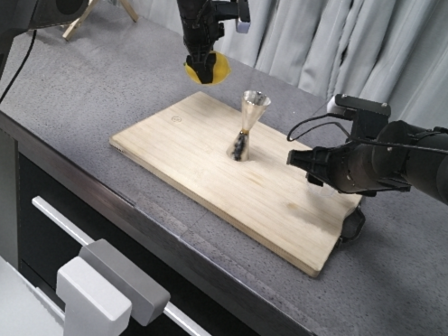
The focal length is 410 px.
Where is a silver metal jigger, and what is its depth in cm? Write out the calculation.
Location: (241, 144)
Endpoints: (232, 159), (258, 92)
Size in pixels = √((258 - 232)² + (159 - 92)²) = 72 px
Physical size ≈ 12.1 cm
Distance = focal length × physical size / size in pixels = 410 × 12.1 / 72 = 68.9 cm
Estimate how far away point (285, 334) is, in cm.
49.6
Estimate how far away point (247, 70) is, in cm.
107.7
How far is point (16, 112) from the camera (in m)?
0.727
